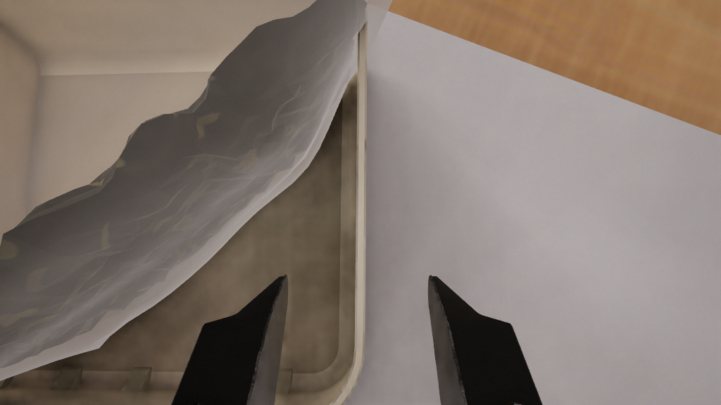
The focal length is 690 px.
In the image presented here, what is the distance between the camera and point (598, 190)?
252 mm

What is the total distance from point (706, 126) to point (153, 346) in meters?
0.229

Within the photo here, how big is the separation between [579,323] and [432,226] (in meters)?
0.062

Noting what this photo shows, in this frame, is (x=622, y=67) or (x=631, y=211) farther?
(x=622, y=67)

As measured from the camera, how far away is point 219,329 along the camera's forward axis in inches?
5.12

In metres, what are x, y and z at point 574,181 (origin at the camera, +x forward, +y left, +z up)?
(0.254, -0.079, 0.008)

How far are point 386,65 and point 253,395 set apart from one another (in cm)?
18.0

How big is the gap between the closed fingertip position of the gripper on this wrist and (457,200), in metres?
0.098

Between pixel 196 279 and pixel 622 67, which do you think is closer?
pixel 196 279

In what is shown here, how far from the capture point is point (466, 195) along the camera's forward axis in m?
0.256

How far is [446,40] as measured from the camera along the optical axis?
0.269 m

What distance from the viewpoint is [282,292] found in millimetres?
156

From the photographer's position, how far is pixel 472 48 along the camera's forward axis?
0.268 m

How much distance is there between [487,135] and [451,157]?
0.016 metres

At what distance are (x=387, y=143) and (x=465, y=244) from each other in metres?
0.048

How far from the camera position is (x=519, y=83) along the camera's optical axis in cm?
26.3

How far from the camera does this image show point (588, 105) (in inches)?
10.20

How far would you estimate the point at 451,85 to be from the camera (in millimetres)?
265

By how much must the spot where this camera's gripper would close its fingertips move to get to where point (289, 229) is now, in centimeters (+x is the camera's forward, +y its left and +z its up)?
(8.9, 2.6, 1.0)

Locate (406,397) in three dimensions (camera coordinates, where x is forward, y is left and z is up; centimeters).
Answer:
(24.4, -1.6, -6.9)

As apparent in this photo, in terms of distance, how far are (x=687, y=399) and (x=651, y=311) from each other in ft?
0.102

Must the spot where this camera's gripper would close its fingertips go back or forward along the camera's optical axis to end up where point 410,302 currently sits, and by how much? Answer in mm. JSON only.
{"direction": "forward", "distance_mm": 83}

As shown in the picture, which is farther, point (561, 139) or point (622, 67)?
point (622, 67)

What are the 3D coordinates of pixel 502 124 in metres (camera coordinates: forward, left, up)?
(0.261, -0.054, 0.030)

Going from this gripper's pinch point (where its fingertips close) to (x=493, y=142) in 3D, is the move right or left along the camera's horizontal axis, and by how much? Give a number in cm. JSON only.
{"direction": "right", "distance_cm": 5.1}
